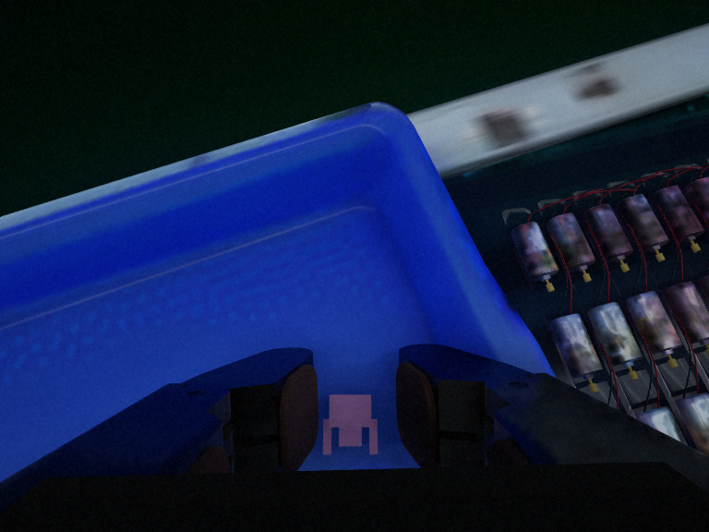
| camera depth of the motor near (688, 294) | 18.4 cm |
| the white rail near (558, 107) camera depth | 25.3 cm |
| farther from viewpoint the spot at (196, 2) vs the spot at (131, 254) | The spot at (196, 2) |
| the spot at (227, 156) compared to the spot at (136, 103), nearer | The spot at (227, 156) |
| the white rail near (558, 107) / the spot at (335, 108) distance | 12.1 cm |
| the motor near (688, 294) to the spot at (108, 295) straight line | 24.5 cm |
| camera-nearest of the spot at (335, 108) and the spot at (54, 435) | The spot at (54, 435) |
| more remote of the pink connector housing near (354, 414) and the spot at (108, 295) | The spot at (108, 295) |
